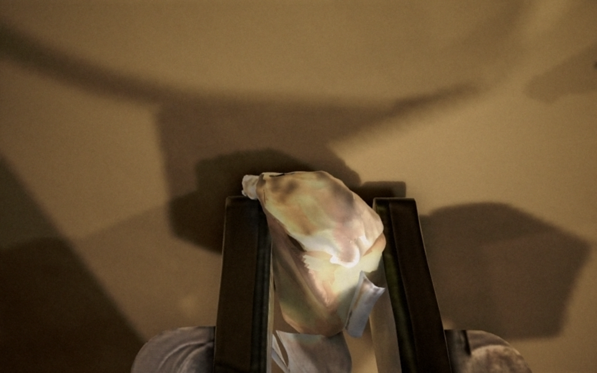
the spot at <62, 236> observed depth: 131 mm
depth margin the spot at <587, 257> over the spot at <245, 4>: 34 mm
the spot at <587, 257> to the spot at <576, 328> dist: 22 mm
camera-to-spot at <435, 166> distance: 121 mm
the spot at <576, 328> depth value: 149 mm
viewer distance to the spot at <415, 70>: 109 mm
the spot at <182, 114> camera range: 113 mm
